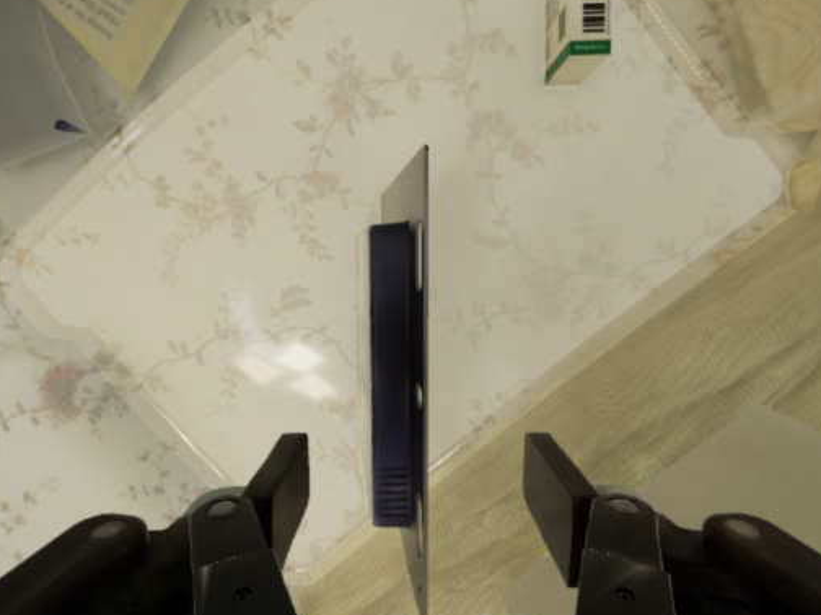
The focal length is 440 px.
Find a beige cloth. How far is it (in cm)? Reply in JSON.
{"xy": [800, 174], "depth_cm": 28.5}
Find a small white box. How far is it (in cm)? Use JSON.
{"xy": [580, 57], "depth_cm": 24.3}
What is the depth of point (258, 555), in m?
0.065
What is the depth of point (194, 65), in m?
0.285
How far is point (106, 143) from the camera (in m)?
0.288
